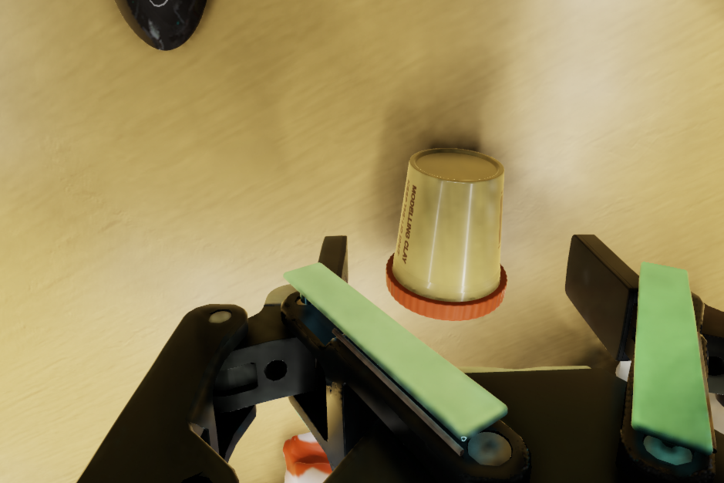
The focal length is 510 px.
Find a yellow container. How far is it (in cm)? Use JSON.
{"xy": [449, 189], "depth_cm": 17.9}
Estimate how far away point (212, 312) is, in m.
0.111
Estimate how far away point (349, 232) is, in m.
0.234
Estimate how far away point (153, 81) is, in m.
0.194
